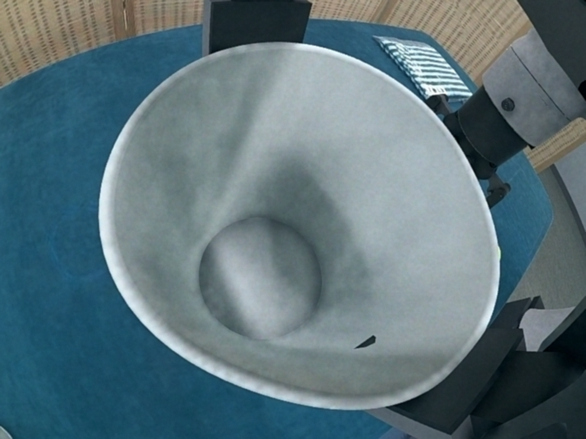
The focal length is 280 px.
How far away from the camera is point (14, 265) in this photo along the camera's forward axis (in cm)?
20.2

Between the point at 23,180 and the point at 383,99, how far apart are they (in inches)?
15.92

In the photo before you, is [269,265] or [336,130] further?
[269,265]

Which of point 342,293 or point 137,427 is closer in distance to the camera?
point 342,293

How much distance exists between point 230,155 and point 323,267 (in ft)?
0.21

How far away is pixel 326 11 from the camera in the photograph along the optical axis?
31.29 inches

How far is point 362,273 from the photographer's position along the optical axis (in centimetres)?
9.2

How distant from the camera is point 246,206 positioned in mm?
111

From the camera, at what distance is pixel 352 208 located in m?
0.10

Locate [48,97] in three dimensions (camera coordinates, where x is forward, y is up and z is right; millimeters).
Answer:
(283, 186, -373)

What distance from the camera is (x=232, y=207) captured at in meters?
0.11

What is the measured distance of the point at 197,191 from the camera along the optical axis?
76 millimetres

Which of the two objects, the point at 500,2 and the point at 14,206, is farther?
the point at 500,2

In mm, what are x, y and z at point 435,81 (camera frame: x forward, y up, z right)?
(523, 310, 320)

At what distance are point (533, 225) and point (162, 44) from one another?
0.85 metres

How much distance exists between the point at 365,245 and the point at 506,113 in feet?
0.65

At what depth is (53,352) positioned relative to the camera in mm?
189

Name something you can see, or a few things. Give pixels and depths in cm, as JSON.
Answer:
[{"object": "white paper cup", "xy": [284, 258], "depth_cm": 11.9}]
